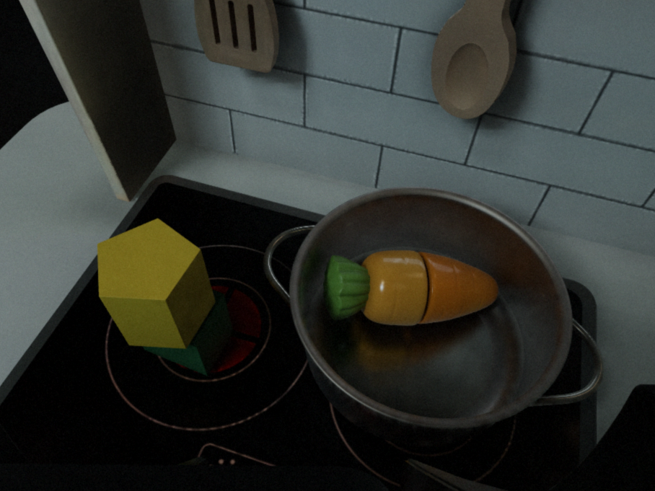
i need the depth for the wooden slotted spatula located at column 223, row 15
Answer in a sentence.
The wooden slotted spatula located at column 223, row 15 appears at a camera distance of 249 mm.
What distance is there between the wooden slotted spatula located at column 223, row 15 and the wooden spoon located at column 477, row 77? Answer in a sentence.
Between the wooden slotted spatula located at column 223, row 15 and the wooden spoon located at column 477, row 77, the distance is 124 mm.
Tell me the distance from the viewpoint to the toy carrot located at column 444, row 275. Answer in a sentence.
From the viewpoint of this photo, the toy carrot located at column 444, row 275 is 250 mm away.
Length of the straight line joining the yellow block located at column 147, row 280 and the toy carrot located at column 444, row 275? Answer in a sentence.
The estimated distance from the toy carrot located at column 444, row 275 to the yellow block located at column 147, row 280 is 136 mm.
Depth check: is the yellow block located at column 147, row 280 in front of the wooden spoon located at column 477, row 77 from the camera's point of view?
yes
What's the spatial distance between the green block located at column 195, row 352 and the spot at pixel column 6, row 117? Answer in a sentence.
The distance separating the green block located at column 195, row 352 and the spot at pixel column 6, row 117 is roughly 1244 mm.
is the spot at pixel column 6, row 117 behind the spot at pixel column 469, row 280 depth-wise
yes
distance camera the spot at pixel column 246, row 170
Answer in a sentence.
Along the camera's viewing axis, the spot at pixel column 246, row 170 is 346 mm out.
